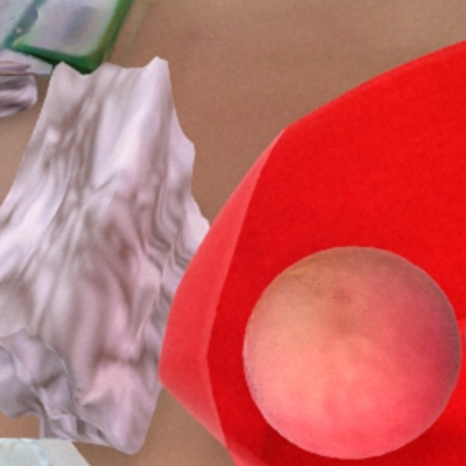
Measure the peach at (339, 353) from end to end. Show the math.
Actual span ≈ 6.5 cm
Edge pixels: (242, 353), (460, 353)
Apparent span = 460 - 242 = 218 px
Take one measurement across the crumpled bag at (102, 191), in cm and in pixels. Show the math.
Actual span ≈ 13.4 cm
Edge pixels: (28, 414), (144, 67)
Apparent span = √((144 - 28)² + (414 - 67)²) = 366 px
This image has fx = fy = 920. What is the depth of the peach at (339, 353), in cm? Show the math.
Distance from the camera = focal length × actual span / apparent span = 920 × 6.5 / 218 = 27.4 cm
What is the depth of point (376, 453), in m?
0.279
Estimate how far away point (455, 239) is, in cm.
32.1
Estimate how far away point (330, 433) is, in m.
0.272
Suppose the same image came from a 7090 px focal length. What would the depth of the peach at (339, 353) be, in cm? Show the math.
Distance from the camera = focal length × actual span / apparent span = 7090 × 6.5 / 218 = 211.4 cm
